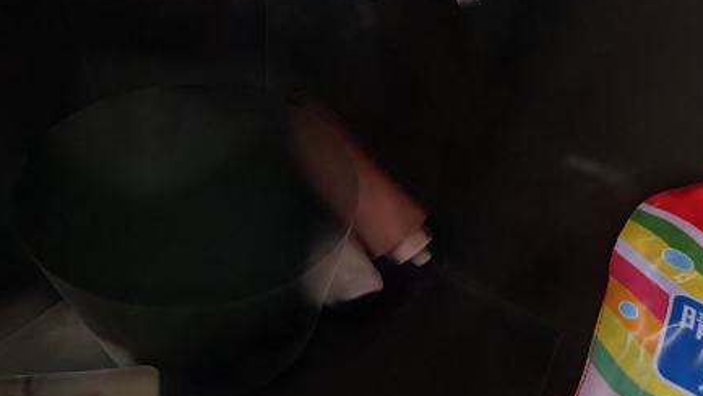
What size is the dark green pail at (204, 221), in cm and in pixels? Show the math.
Actual span ≈ 24.6 cm
Opposite edges: (107, 99), (305, 348)
Apparent span = √((305 − 107)² + (348 − 99)²) = 318 px
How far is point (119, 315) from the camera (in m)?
0.27
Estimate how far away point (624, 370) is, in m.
0.37
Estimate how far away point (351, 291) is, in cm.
43.9
